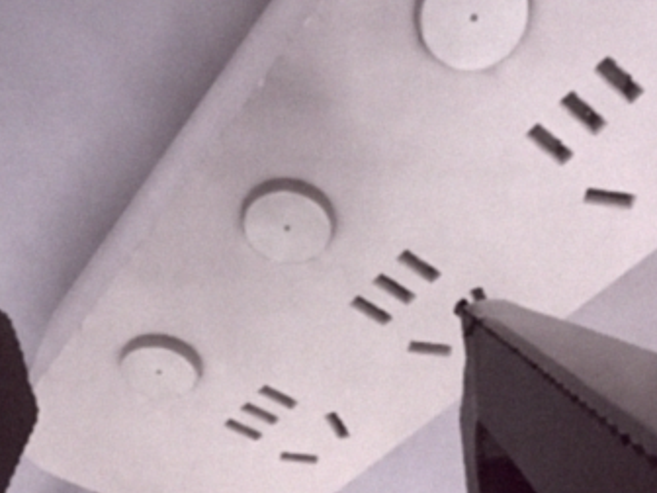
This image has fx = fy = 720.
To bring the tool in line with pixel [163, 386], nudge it left.
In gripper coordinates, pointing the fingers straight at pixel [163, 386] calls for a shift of 2.7 centimeters left and 3.8 centimeters down.
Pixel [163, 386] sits 13.7 centimeters from the camera.
